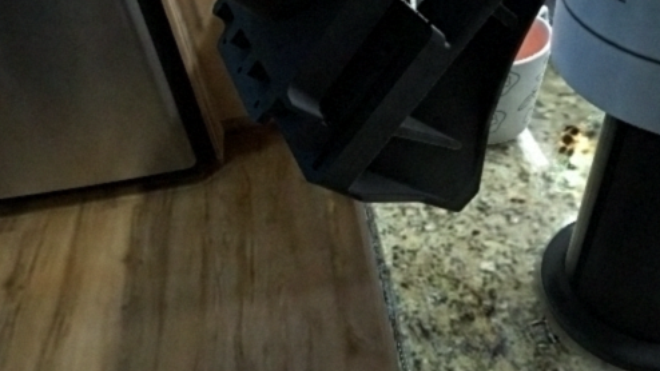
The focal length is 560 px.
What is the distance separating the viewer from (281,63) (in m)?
0.144

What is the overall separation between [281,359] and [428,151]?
4.179 ft

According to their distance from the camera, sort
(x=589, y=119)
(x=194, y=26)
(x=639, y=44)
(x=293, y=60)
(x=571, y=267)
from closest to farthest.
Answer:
1. (x=293, y=60)
2. (x=639, y=44)
3. (x=571, y=267)
4. (x=589, y=119)
5. (x=194, y=26)

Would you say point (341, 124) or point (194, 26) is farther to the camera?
point (194, 26)

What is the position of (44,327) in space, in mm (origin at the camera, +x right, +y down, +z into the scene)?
(-778, 389, 1525)

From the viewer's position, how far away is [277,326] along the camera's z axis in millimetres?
1438

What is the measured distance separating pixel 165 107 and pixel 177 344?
0.670m

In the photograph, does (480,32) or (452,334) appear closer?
(480,32)

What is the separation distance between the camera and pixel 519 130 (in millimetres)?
526

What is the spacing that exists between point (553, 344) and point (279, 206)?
1399mm

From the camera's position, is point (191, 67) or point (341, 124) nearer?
point (341, 124)

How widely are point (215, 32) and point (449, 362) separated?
1475mm

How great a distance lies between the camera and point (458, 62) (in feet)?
0.530

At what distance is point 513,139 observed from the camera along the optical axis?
21.14 inches

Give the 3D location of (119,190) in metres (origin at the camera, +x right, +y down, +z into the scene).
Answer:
(-0.709, 0.017, 1.895)

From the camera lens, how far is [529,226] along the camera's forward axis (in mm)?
460

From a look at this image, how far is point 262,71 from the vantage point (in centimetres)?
15.7

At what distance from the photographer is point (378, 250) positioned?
46.2 centimetres

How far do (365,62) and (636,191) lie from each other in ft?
0.713

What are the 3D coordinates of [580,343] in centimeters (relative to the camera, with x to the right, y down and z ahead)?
(16.8, 10.7, 37.7)

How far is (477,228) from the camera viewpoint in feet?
1.524

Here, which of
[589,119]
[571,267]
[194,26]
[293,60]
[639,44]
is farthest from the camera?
[194,26]

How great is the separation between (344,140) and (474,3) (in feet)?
0.147
